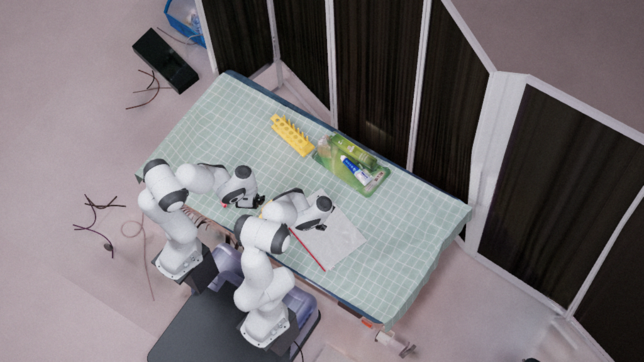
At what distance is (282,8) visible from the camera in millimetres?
4426

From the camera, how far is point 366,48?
13.144ft

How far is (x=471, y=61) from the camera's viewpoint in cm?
324.2

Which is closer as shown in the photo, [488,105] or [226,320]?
[488,105]

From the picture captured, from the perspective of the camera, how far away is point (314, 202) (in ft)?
11.676

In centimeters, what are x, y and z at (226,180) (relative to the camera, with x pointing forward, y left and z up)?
(363.4, 39.6, 0.4)

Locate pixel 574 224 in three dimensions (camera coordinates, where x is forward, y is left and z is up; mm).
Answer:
(3687, -1066, -184)

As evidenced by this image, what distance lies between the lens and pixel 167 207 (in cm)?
326.4

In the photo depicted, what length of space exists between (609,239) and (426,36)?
1.123m

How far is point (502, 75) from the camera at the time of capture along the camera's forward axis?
3.079 m

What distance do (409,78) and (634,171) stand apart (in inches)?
47.21

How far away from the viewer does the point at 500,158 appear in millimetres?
3617

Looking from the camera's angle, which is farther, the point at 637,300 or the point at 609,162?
the point at 637,300

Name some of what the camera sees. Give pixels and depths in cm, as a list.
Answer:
- yellow test tube rack (299, 146): 413.1 cm
- green blister package (329, 158): 407.1 cm

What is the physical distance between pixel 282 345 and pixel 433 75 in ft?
4.493

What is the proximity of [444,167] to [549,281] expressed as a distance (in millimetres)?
774

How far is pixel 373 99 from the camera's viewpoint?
14.269 ft

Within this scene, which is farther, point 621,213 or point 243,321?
point 243,321
